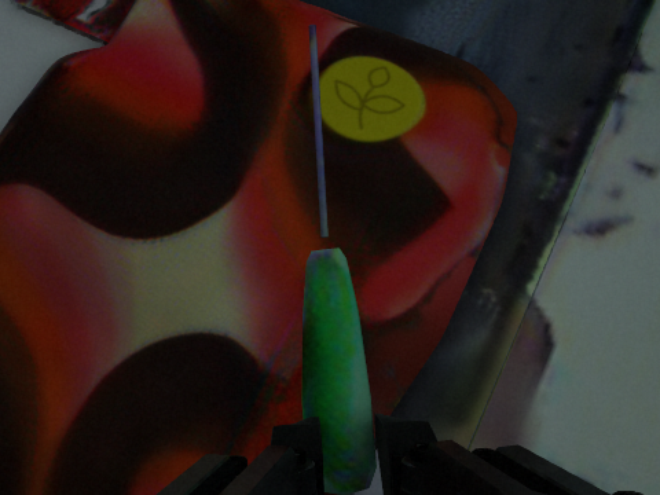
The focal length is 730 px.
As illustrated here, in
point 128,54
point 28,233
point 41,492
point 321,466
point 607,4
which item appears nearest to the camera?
point 321,466

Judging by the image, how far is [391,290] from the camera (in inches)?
12.08

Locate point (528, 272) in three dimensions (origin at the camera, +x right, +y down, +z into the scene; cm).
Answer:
(8.8, 1.1, 33.2)

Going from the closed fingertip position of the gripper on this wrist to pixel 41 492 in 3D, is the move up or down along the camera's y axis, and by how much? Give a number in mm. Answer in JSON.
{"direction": "down", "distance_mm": 40}

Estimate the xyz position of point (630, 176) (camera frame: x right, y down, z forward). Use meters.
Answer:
(0.138, -0.033, 0.345)

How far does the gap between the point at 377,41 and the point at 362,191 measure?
8.0cm

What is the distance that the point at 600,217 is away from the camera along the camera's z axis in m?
0.339

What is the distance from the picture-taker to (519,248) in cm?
33.5

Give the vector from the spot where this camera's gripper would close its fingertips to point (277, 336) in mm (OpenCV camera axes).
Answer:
(-26, -19, 68)

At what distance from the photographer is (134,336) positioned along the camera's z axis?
296 mm

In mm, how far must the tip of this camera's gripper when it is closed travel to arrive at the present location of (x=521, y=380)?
117

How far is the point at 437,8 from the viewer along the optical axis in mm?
374

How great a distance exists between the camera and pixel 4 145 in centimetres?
33.2

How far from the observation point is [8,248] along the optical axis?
30.8 centimetres

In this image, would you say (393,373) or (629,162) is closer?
(393,373)

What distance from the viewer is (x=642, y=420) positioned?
0.312 meters

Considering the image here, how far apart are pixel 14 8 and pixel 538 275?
0.974ft

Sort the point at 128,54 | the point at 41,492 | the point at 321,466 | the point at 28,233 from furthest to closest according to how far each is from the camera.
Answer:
1. the point at 128,54
2. the point at 28,233
3. the point at 41,492
4. the point at 321,466

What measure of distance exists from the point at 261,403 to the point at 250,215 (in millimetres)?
79

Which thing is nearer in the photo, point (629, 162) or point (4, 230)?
point (4, 230)

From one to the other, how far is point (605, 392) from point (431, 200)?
10.9 centimetres

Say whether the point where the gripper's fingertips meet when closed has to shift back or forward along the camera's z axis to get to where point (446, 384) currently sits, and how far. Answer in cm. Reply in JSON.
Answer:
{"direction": "forward", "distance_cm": 8.8}

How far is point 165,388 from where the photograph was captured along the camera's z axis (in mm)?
290

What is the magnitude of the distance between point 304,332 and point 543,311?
148 millimetres

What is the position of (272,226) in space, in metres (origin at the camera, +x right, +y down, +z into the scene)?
(-0.024, -0.009, 0.310)

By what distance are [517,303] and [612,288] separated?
1.65 inches

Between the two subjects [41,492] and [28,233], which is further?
[28,233]
